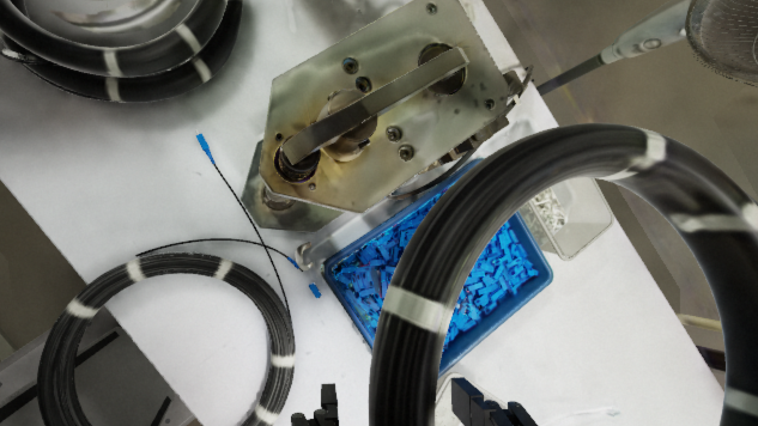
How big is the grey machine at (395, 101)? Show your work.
Physical span ≈ 33.4 cm
Edge pixels: (243, 188), (487, 50)
Span in pixels = sqrt((487 - 243)^2 + (188 - 50)^2) = 280 px
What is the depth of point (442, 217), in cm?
16.0
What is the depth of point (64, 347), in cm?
39.4
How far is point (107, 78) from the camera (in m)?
0.416
